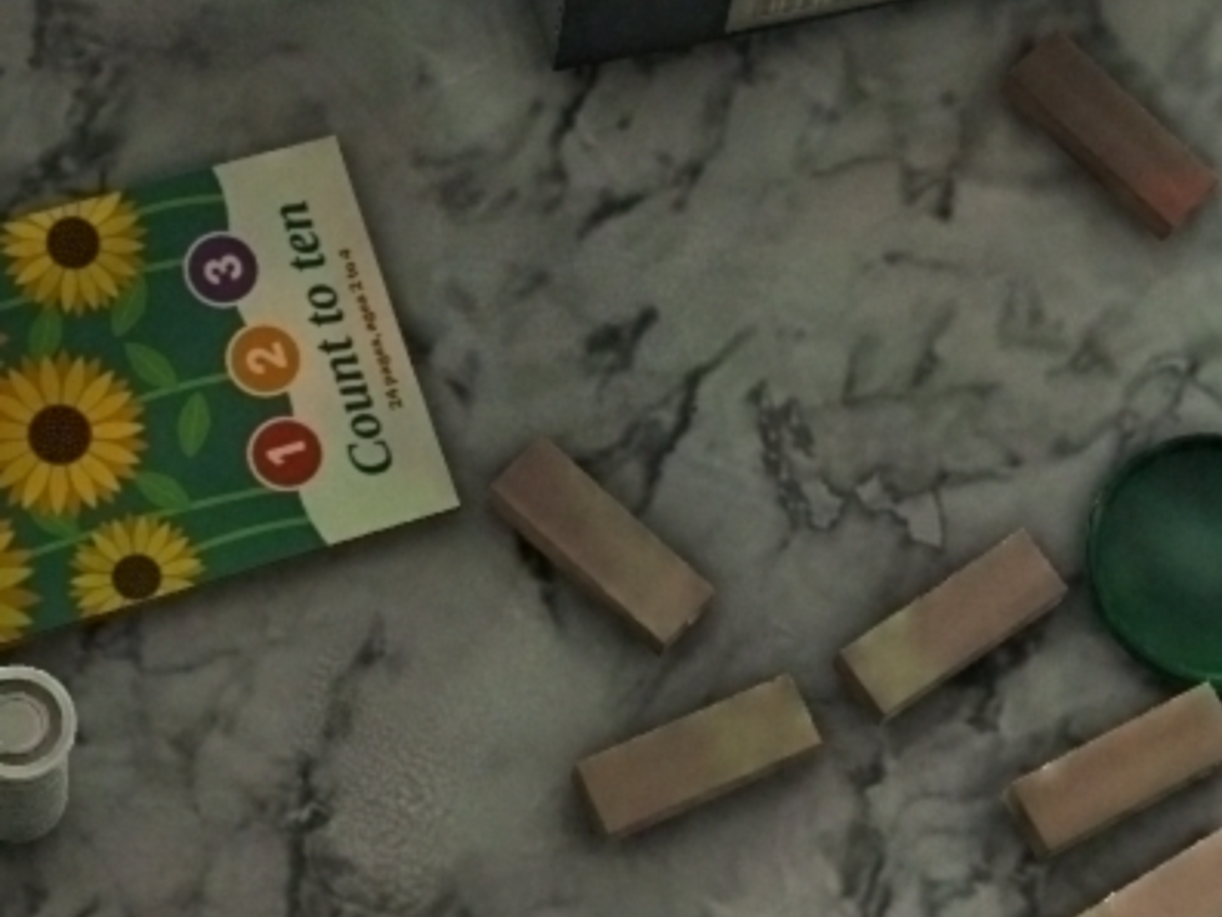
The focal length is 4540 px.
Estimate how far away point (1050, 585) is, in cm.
144.8
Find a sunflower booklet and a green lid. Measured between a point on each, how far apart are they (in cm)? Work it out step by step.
Sunflower booklet: at (131, 368), depth ≈ 142.6 cm
Green lid: at (1177, 526), depth ≈ 147.3 cm
Offset in the image plane ≈ 33.7 cm
Depth offset = 147.3 - 142.6 = 4.7 cm
Total distance = √(offset in the image plane² + depth offset²) = √(33.7² + 4.7²) = 34.0 cm
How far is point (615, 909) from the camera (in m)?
1.41
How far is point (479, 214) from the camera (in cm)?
147.4
